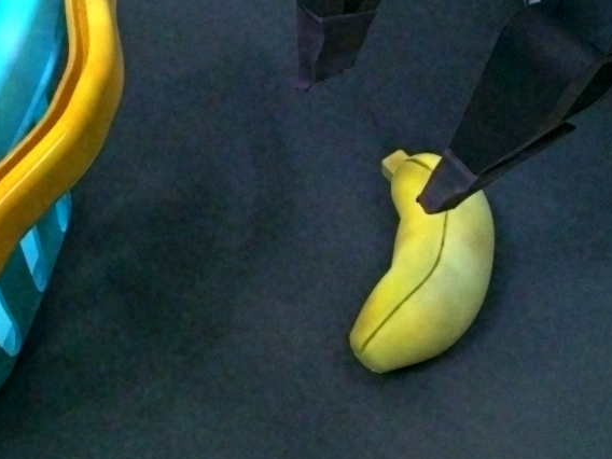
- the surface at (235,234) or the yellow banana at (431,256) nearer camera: The yellow banana at (431,256)
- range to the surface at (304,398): 31.3 centimeters
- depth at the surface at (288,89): 40.0 centimeters
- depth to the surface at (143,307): 33.8 centimeters
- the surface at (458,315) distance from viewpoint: 29.9 centimeters
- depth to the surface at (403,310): 29.5 centimeters
